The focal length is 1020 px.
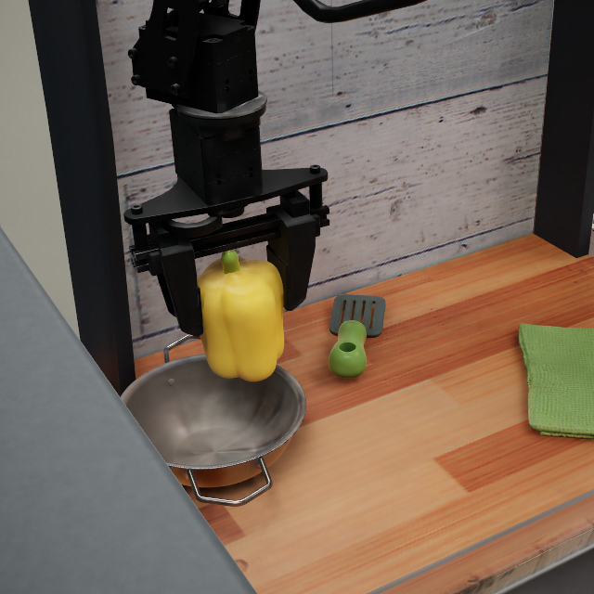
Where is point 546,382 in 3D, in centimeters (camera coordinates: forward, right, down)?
(57.9, 14.2, 4.9)

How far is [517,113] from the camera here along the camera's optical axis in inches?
27.11

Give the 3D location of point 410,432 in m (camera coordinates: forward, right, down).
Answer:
(0.553, 0.062, 0.074)

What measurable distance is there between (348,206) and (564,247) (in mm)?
173

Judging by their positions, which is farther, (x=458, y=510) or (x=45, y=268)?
(x=45, y=268)

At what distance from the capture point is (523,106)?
68.9 centimetres

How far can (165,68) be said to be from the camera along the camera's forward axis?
17.36 inches

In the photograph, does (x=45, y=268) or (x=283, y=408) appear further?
(x=45, y=268)

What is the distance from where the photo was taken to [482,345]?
2.046 ft

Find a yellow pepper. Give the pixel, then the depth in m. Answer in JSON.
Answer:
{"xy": [252, 309], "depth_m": 0.489}

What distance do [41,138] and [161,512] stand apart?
0.991m

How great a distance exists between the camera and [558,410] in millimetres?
557

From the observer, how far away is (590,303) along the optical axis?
2.172 ft

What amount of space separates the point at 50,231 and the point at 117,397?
3.245 ft

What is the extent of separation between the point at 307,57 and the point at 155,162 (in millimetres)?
108

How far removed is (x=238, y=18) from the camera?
458 millimetres

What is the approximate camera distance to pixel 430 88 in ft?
2.111

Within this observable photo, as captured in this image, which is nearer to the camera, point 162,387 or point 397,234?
point 162,387
